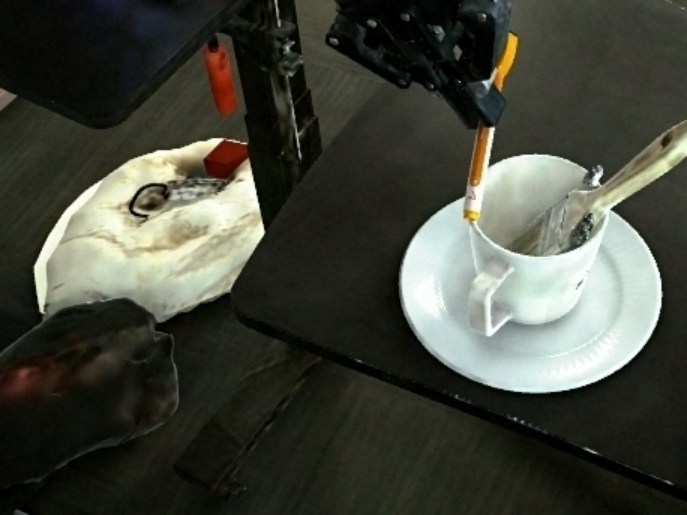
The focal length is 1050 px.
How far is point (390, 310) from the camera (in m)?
0.776
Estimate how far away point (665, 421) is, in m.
0.708
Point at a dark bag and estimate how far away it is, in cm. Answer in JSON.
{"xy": [125, 379], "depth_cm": 144.1}
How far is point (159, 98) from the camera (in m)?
1.966
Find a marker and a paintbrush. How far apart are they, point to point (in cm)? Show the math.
Marker: at (473, 210), depth ≈ 64.4 cm
Paintbrush: at (575, 216), depth ≈ 70.1 cm
Difference across the image ≈ 7.3 cm
Depth difference = 70.1 - 64.4 = 5.7 cm
Straight-line distance = √(difference across the image² + depth difference²) = √(7.3² + 5.7²) = 9.3 cm
